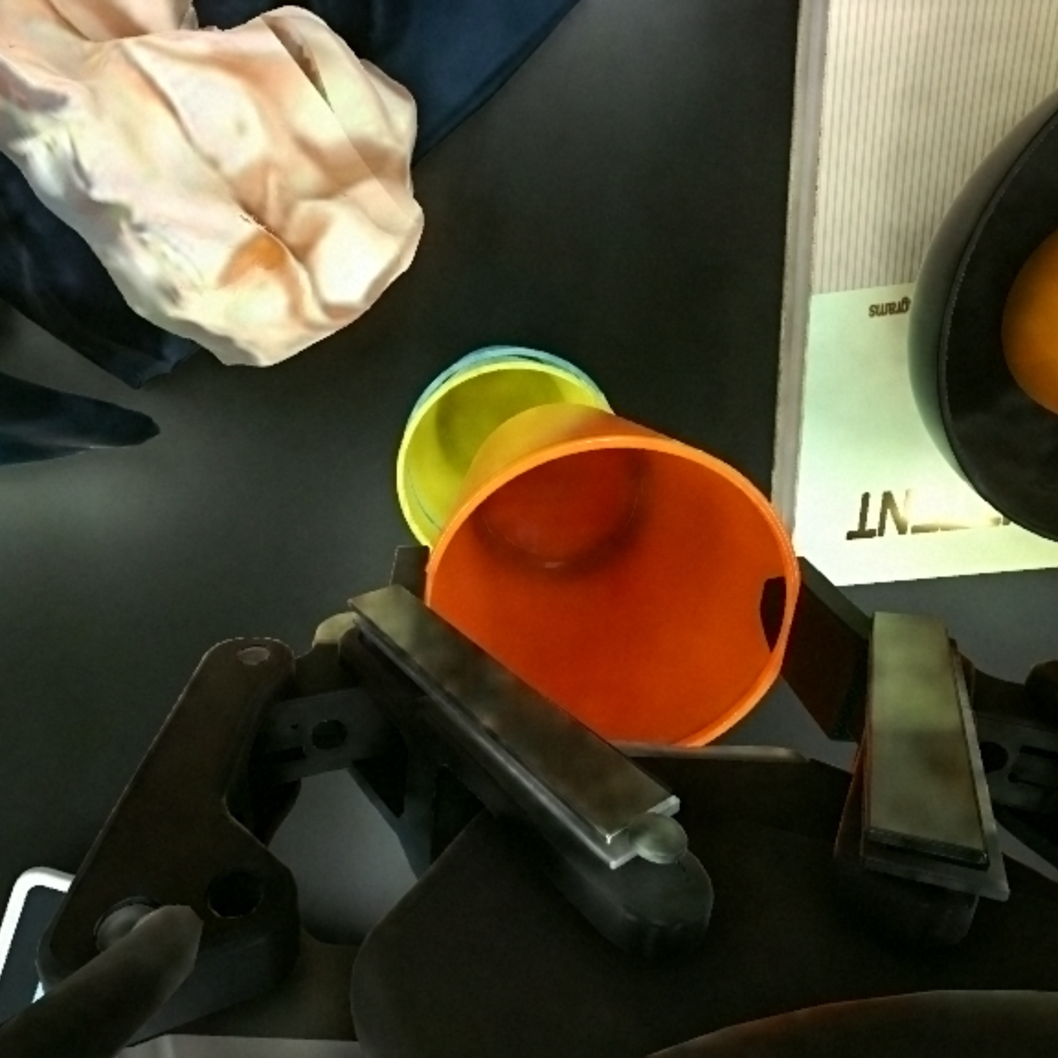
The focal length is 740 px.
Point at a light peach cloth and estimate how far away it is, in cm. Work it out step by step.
Location: (219, 138)
Opposite edges: (51, 210), (285, 5)
Apparent span = √((285 − 51)² + (210 − 5)²) = 311 px
True span ≈ 10.6 cm
Distance = focal length × true span ÷ apparent span = 740 × 10.6 ÷ 311 = 25.2 cm
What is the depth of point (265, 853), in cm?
7.8
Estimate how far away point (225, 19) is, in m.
0.26
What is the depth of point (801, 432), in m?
0.30
